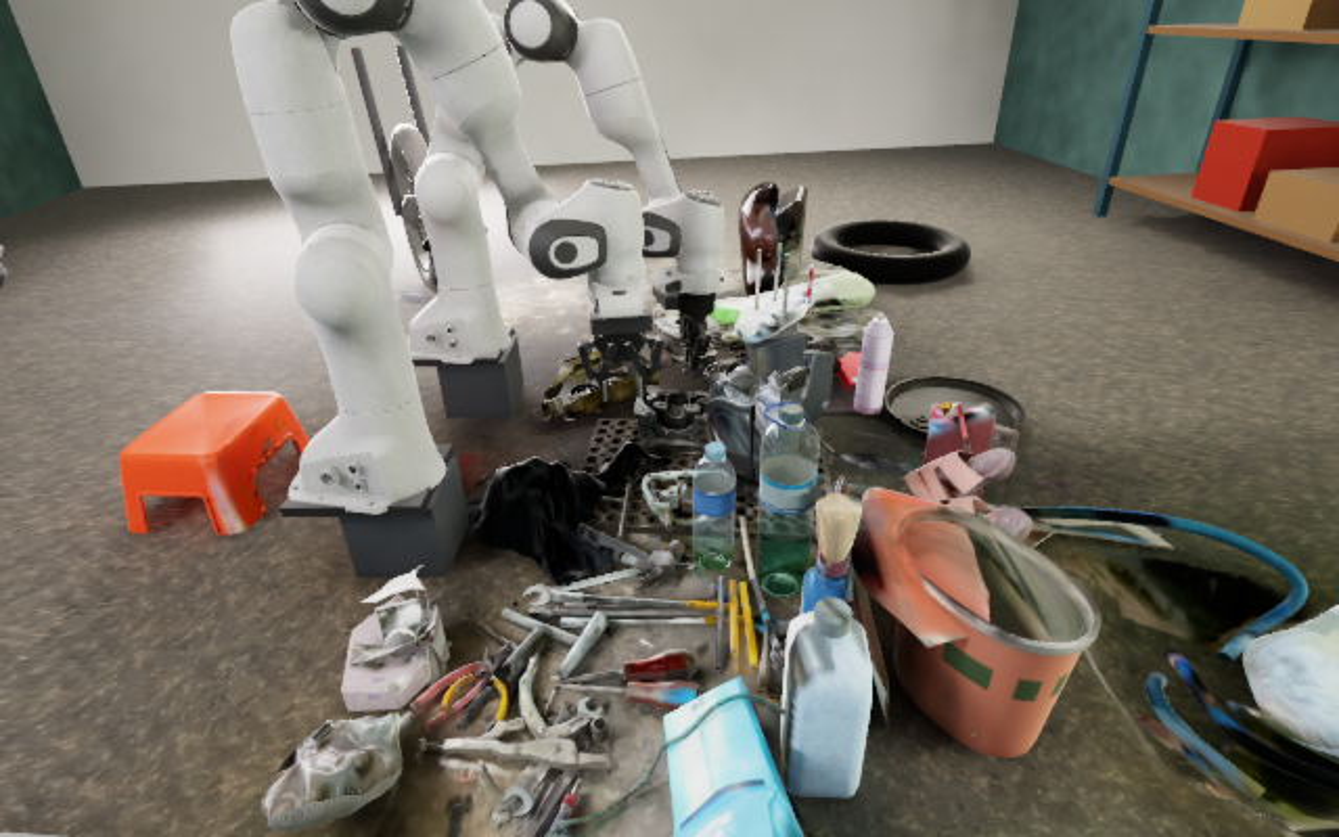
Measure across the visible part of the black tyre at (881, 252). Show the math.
True size ≈ 47.9 cm
Edges: (810, 252), (970, 252)
Size in the image = 970 - 810 = 160 px
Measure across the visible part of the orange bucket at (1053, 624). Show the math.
True size ≈ 23.9 cm
Edges: (921, 709), (1020, 540)
Size in the image = sqrt((1020 - 921)^2 + (709 - 540)^2) = 196 px
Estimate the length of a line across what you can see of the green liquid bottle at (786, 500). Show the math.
True size ≈ 7.2 cm
Edges: (759, 499), (813, 501)
Size in the image = sqrt((813 - 759)^2 + (501 - 499)^2) = 54 px
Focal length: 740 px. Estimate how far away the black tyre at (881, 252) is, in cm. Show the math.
Distance = focal length * true size / size in the image = 740 * 47.9 / 160 = 221.5 cm
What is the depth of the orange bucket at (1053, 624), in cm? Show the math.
Distance = focal length * true size / size in the image = 740 * 23.9 / 196 = 90.2 cm
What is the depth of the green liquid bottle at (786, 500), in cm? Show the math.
Distance = focal length * true size / size in the image = 740 * 7.2 / 54 = 98.7 cm
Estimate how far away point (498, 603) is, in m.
1.09
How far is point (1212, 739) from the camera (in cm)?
93.2
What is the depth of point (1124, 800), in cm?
80.8
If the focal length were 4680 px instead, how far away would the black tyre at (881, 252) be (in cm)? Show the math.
Distance = focal length * true size / size in the image = 4680 * 47.9 / 160 = 1401.1 cm
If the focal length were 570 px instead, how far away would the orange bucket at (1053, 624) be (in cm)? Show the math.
Distance = focal length * true size / size in the image = 570 * 23.9 / 196 = 69.5 cm
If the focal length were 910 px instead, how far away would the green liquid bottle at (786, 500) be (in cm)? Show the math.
Distance = focal length * true size / size in the image = 910 * 7.2 / 54 = 121.3 cm
